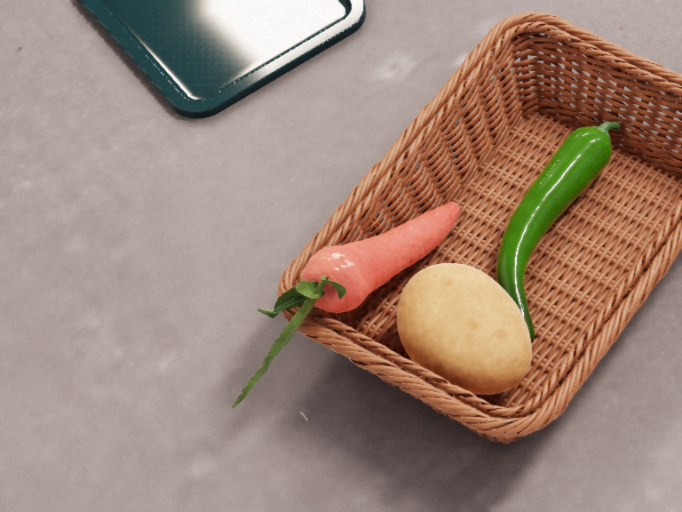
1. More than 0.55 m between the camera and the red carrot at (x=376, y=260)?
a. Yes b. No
a.
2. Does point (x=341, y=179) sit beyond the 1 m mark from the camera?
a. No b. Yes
b.
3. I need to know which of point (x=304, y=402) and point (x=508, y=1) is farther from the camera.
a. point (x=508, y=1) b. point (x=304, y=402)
a.
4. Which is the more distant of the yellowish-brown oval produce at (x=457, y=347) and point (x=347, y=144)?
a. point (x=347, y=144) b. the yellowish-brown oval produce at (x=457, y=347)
a.
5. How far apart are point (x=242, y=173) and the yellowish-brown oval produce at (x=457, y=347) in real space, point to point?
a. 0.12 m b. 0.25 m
b.
